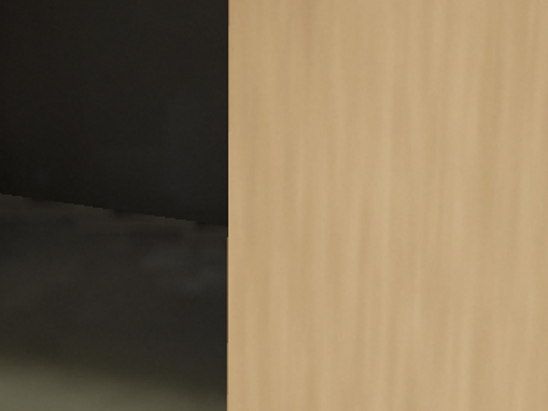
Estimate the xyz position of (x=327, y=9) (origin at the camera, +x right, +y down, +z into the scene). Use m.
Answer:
(0.010, -0.038, 0.370)

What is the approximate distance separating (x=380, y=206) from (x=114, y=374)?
0.50m

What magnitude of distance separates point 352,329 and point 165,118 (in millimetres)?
681

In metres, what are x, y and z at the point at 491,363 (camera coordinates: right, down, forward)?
(0.043, 0.031, 0.379)

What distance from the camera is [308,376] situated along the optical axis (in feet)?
1.30

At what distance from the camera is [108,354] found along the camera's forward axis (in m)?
0.89

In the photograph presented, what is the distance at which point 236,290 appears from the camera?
39.6 cm

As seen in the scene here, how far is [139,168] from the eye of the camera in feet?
3.53

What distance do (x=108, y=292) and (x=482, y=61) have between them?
0.62 m

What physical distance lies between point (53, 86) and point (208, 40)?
0.10 m

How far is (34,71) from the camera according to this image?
108.5cm

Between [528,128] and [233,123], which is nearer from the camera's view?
[528,128]

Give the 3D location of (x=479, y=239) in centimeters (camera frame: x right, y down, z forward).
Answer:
(4.0, 0.7, 37.2)

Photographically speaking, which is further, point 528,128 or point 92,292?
point 92,292

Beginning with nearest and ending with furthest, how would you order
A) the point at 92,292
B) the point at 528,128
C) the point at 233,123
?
the point at 528,128
the point at 233,123
the point at 92,292

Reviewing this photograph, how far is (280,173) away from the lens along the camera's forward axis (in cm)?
38.4

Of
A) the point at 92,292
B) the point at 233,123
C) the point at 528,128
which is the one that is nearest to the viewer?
the point at 528,128

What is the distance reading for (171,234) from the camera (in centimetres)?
105.1

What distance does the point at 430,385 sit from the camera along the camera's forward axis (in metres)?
0.39

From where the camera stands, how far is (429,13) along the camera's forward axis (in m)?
0.36

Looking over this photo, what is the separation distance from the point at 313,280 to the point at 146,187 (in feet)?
2.28
